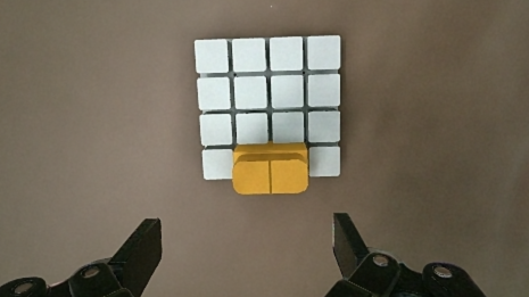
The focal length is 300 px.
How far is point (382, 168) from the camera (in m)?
0.293
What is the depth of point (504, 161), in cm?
29.1
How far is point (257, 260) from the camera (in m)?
0.310
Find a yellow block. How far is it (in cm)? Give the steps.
Location: (288, 175)
Endpoints: (232, 168), (308, 166)
Apparent size = √((308 − 232)² + (168 − 166)²) = 76 px
Real size ≈ 5.9 cm
Distance = focal length × real size ÷ apparent size = 300 × 5.9 ÷ 76 = 23.3 cm
